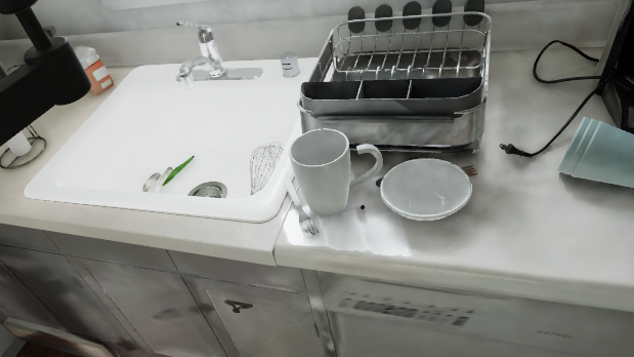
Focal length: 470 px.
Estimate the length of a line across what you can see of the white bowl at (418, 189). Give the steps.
True size ≈ 14.0 cm
Opposite edges: (380, 189), (472, 189)
Size in the image = 472 - 380 = 92 px
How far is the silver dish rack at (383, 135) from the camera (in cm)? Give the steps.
True size ≈ 32.8 cm
Opposite edges: (312, 68), (488, 75)
Size in the image = √((488 - 312)² + (75 - 68)²) = 176 px
Depth = focal length × true size / size in the image = 470 × 32.8 / 176 = 87.6 cm
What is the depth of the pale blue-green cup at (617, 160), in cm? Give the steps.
True size ≈ 7.9 cm
Opposite edges: (613, 183), (623, 130)
Size in the image = √((623 - 613)² + (183 - 130)²) = 54 px
Depth = focal length × true size / size in the image = 470 × 7.9 / 54 = 68.8 cm
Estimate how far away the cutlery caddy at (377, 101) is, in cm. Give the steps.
True size ≈ 28.6 cm
Opposite edges: (302, 104), (481, 99)
Size in the image = √((481 - 302)² + (104 - 99)²) = 179 px
Depth = focal length × true size / size in the image = 470 × 28.6 / 179 = 75.1 cm
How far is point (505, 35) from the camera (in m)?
1.03
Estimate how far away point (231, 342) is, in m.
1.24
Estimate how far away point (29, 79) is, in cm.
33.7
